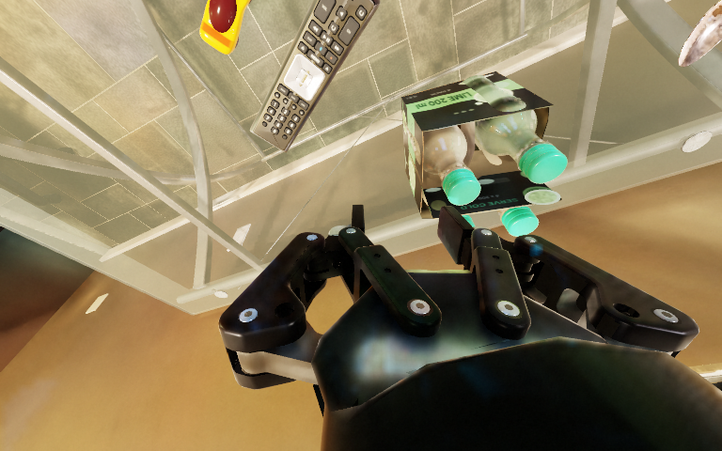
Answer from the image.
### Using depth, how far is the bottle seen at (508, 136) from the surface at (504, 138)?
I'd say 0.3 centimetres.

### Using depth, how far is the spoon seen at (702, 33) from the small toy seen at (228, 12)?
I'd say 48.3 centimetres.

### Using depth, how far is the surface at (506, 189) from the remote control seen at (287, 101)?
I'd say 24.5 centimetres.

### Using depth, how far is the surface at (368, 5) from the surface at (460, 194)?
I'd say 18.8 centimetres.

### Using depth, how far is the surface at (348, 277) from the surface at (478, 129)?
I'd say 20.0 centimetres.

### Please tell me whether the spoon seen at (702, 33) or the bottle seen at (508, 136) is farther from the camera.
the spoon

